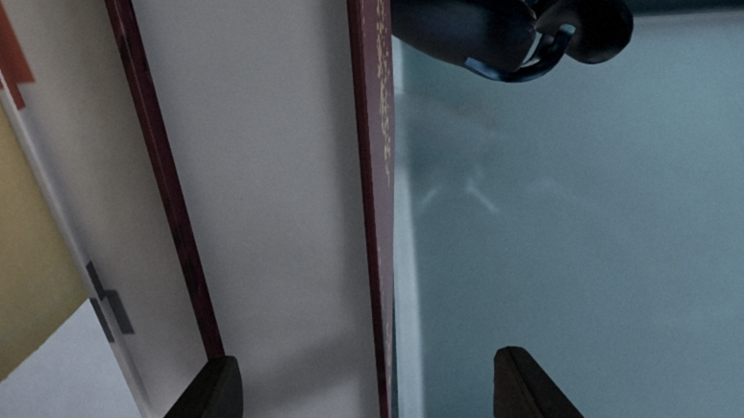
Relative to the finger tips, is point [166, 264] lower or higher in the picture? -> Point [166, 264] is higher in the picture.
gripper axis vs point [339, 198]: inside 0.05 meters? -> Yes.
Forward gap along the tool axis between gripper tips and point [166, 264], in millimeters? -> Roughly 36 millimeters.
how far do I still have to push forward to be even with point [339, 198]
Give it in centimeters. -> About 1.8 centimeters along the axis.
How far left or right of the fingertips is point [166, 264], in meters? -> Estimate: 0.052 meters to the left.
